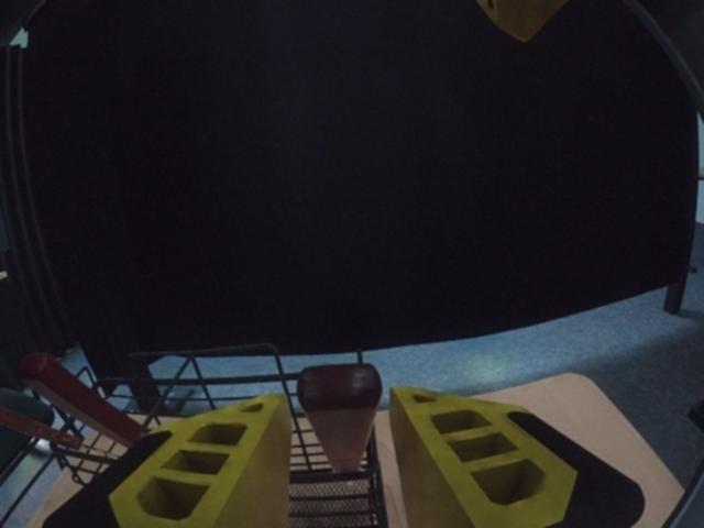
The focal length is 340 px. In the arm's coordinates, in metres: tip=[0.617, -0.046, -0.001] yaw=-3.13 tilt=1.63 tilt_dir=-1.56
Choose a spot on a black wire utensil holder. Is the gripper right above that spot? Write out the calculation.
Black wire utensil holder: at (294, 476)
Where the gripper would land: (341, 418)
Offset right in the picture ≈ -0.026 m
Offset up in the picture ≈ 0.013 m, after correcting for the viewing angle (in raw pixels, the point is below the landing spot)
Picture right, in the arm's axes = (cos(yaw), sin(yaw)) = (cos(-3.13), sin(-3.13)) = (-1.000, -0.012)
Picture up, in the arm's axes = (-sin(yaw), cos(yaw)) = (0.012, -1.000)
Move = offset right × picture right + offset up × picture up = -0.026 × (-1.000, -0.012) + 0.013 × (0.012, -1.000) = (0.026, -0.013) m
Goal = tip + move = (0.617, -0.046) + (0.026, -0.013) = (0.643, -0.059) m
Length of the move = √(0.026² + (-0.013)²) = 0.029 m
Lined up (within 0.02 m)? 0.029 ≥ 0.02, so no
